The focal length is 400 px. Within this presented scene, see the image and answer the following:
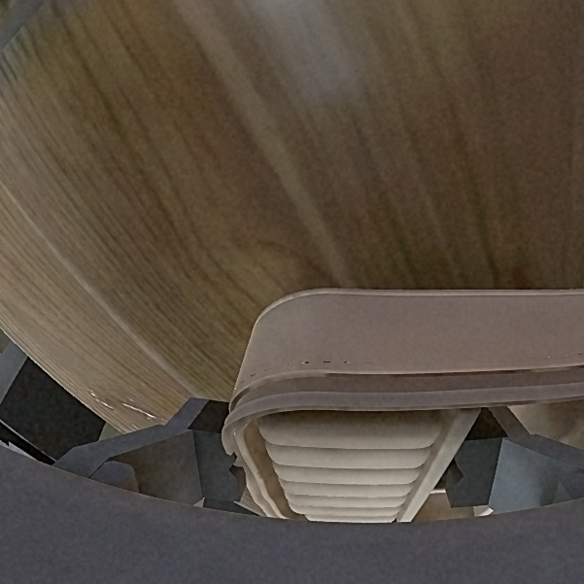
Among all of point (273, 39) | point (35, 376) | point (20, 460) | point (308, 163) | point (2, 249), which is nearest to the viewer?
point (20, 460)

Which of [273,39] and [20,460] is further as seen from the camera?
[273,39]

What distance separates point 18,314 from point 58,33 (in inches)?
6.28

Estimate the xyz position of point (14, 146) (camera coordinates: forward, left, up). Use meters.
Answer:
(0.118, 0.104, 0.048)

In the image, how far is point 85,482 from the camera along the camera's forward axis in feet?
0.145

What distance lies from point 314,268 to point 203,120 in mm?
60

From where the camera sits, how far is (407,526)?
3.9 centimetres

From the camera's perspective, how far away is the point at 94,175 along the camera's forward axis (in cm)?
12.1

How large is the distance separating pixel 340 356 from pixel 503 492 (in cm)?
4.5

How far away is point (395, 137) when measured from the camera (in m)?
0.098

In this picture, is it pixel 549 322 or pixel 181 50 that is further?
pixel 181 50

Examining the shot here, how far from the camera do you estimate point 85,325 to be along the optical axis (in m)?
0.183

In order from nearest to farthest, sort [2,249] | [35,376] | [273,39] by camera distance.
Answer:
[273,39] → [2,249] → [35,376]

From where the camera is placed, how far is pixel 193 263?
14.1 centimetres

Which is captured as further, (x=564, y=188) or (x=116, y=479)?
(x=564, y=188)

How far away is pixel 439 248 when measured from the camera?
0.395 feet

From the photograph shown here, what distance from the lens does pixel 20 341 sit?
8.42 inches

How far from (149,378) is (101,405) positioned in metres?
0.074

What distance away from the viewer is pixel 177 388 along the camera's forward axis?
206 mm

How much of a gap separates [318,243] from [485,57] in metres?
0.074

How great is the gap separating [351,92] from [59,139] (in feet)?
0.316

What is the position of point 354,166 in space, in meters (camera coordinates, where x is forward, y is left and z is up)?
(0.106, -0.017, 0.034)

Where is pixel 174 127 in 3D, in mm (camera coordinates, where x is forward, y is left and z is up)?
(106, 35, 46)
